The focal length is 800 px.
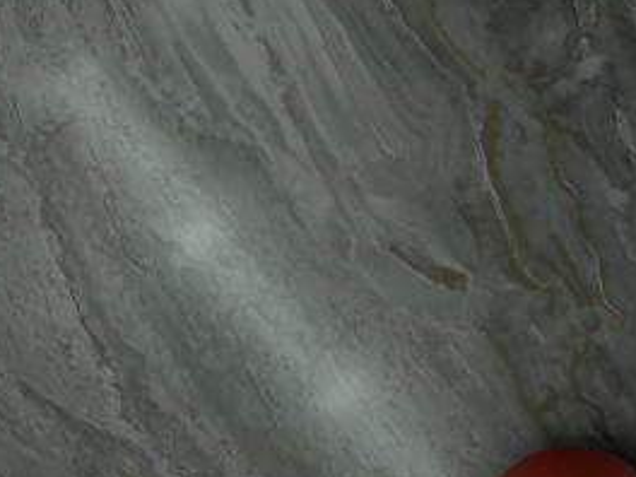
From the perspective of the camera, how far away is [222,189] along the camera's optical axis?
238 mm

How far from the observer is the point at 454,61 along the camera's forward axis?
211 millimetres

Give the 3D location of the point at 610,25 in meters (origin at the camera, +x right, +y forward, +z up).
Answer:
(0.076, 0.196, 0.058)

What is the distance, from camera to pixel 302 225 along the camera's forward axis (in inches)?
9.13

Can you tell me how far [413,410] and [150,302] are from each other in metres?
0.090

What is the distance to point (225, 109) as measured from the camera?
233mm

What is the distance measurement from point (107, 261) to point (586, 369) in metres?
0.153

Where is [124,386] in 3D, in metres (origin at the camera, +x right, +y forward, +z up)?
(-0.066, 0.261, -0.049)

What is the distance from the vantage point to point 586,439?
21.7 cm

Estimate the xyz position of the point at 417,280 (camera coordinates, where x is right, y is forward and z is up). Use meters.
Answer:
(0.028, 0.224, -0.012)

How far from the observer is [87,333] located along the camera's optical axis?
0.262 metres

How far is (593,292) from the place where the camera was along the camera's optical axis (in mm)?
210

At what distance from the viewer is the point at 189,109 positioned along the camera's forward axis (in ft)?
0.777

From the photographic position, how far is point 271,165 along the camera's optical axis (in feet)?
0.760
